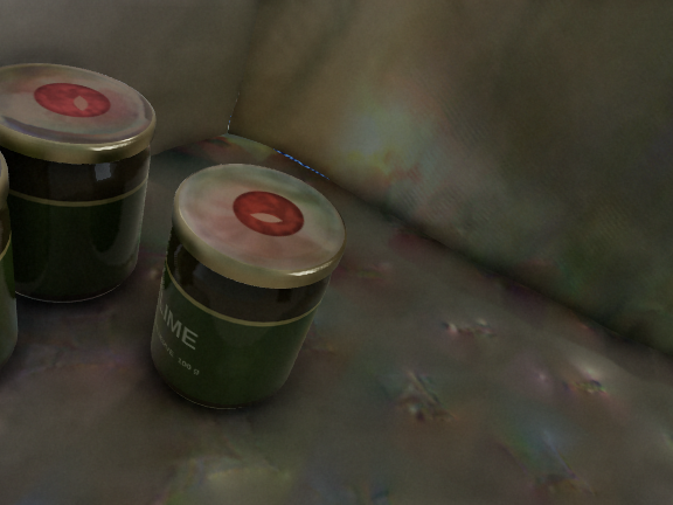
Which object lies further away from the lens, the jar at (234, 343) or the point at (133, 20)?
The point at (133, 20).
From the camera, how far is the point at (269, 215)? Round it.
15 centimeters.
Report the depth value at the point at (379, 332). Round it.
22 centimeters.
